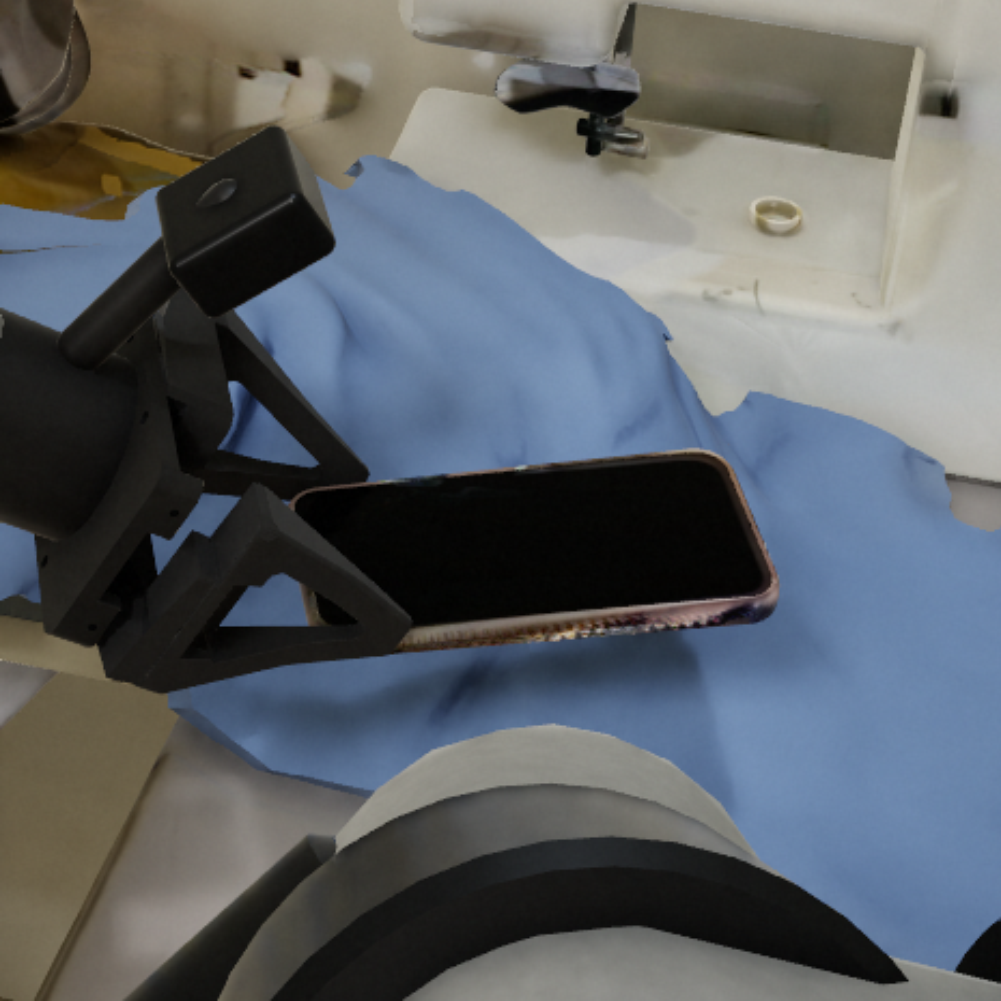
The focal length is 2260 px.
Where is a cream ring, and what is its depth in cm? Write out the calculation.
Location: (778, 229)
Endpoints: (749, 216), (802, 216)
Apparent size = 802 - 749 = 53 px
Actual size ~ 2.5 cm
Distance from the camera = focal length * actual size / apparent size = 2260 * 2.5 / 53 = 106.6 cm
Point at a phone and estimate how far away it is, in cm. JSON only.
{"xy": [659, 565], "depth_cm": 71.9}
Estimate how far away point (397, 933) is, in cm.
25.2
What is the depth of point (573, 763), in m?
0.364
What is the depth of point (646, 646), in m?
0.823
